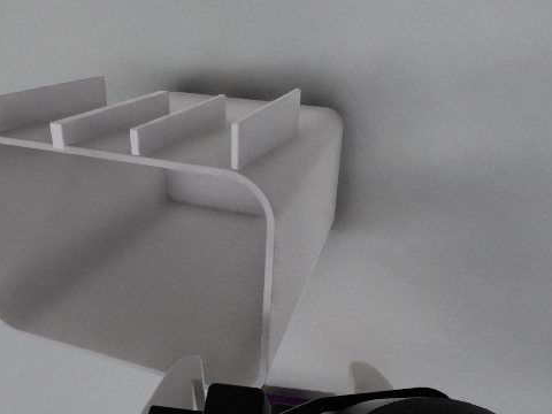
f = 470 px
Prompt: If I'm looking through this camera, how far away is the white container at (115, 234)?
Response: About 19.4 cm from the camera.

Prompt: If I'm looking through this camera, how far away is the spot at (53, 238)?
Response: About 16.5 cm from the camera.

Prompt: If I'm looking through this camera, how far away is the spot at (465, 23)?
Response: About 16.5 cm from the camera.

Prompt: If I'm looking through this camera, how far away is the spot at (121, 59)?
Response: About 21.4 cm from the camera.

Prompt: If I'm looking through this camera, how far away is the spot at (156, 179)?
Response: About 21.8 cm from the camera.

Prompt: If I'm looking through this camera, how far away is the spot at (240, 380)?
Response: About 12.8 cm from the camera.

